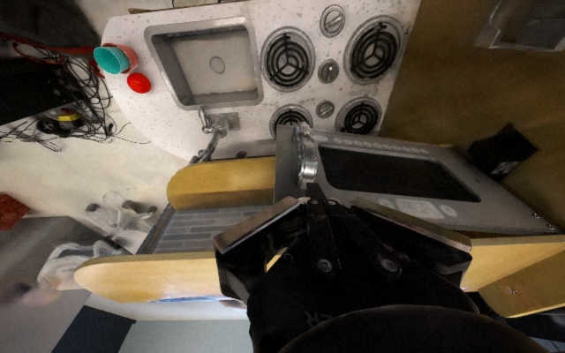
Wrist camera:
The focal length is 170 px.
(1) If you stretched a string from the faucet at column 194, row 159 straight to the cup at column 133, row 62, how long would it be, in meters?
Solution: 0.252 m.
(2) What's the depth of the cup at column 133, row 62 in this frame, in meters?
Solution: 0.398 m.
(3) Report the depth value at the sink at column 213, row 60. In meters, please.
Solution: 0.479 m.
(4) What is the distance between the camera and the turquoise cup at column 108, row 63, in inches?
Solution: 15.2 in.
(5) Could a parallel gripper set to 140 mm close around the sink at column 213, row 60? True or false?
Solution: False.
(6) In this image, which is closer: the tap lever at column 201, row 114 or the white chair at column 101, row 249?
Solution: The tap lever.
